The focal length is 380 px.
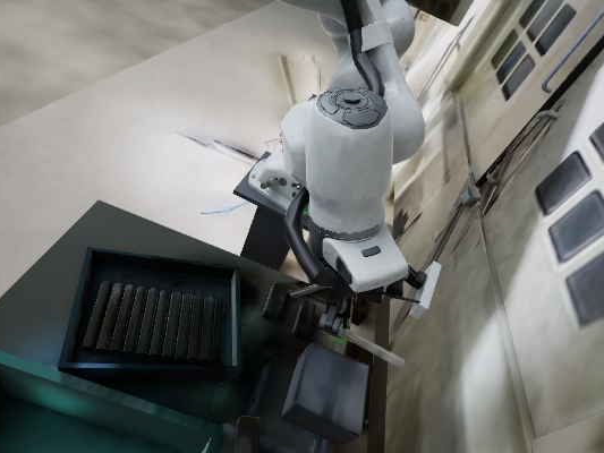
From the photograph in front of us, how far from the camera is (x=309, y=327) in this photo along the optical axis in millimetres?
741

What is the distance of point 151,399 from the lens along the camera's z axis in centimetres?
58.6

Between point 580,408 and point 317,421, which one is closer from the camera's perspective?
point 580,408

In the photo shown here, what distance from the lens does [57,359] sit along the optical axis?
57.8 cm

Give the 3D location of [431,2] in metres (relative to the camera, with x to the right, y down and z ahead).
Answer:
(0.406, -0.706, 1.207)

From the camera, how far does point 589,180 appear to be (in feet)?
1.973

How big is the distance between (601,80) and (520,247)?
31.5cm

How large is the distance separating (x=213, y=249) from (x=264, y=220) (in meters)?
0.202

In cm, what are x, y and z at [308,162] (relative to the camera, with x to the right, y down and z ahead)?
(0.7, -6.6, 39.0)

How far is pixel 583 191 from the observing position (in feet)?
1.986

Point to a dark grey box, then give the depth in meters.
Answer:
(325, 392), 0.615 meters

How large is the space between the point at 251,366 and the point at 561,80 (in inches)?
32.58

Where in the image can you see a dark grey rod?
(128, 291)

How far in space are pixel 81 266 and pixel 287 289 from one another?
1.282 ft

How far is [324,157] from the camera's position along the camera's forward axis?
36.5 centimetres

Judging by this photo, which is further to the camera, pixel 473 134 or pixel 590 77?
pixel 473 134

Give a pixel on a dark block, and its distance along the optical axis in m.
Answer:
(279, 293), 0.770 m

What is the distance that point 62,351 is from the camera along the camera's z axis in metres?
0.552

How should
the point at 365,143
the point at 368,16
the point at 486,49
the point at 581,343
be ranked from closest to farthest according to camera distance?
the point at 365,143 < the point at 368,16 < the point at 581,343 < the point at 486,49

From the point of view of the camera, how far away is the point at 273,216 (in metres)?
0.970
